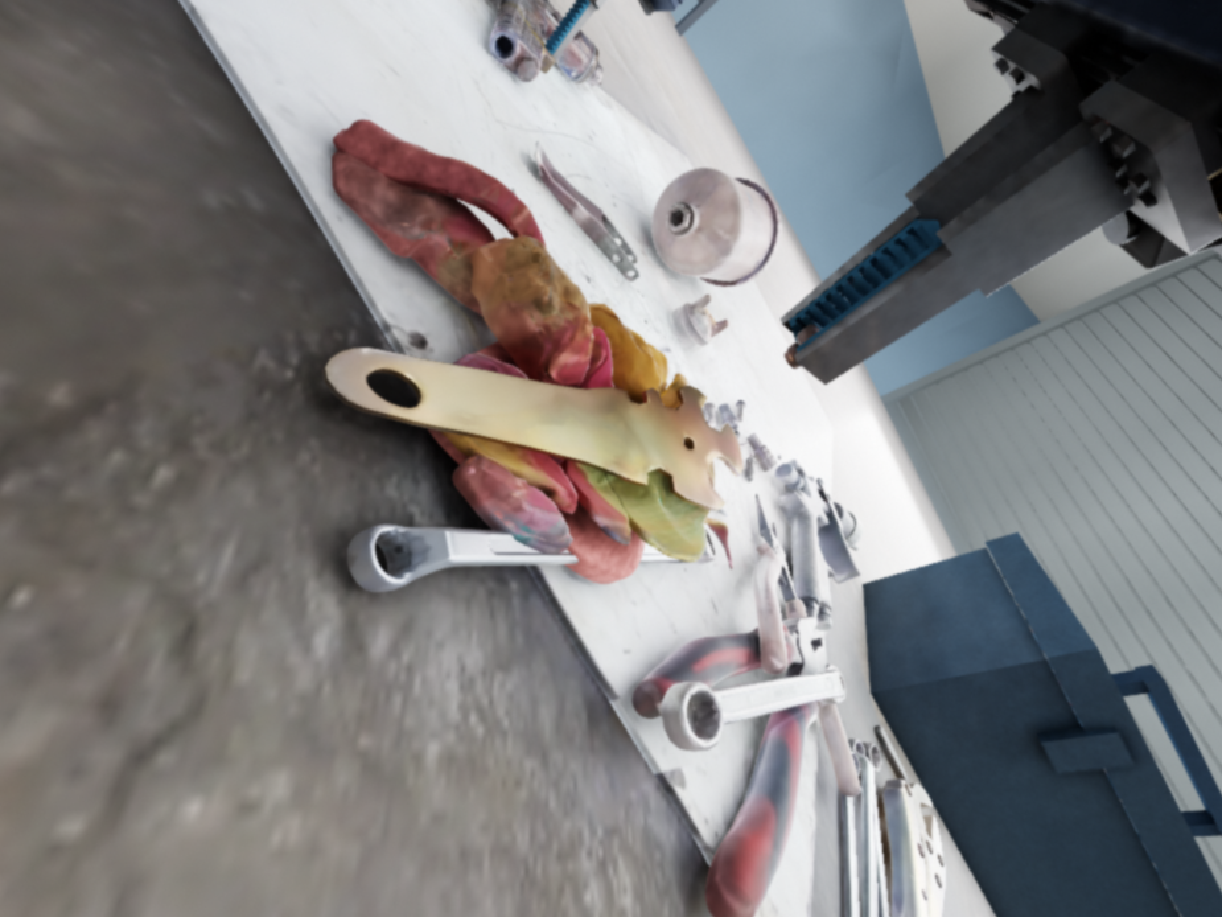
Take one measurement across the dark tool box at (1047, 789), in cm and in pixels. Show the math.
Physical size ≈ 21.0 cm
Edge pixels: (954, 842), (1182, 714)
Size in pixels = √((1182 - 954)² + (842 - 714)²) = 261 px
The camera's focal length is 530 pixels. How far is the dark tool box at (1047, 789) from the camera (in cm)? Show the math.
Depth = focal length × physical size / size in pixels = 530 × 21.0 / 261 = 42.6 cm
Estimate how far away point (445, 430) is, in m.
0.151
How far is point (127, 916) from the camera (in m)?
0.079
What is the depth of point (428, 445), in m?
0.166
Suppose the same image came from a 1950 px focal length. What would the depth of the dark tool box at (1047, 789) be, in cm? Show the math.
Depth = focal length × physical size / size in pixels = 1950 × 21.0 / 261 = 156.9 cm
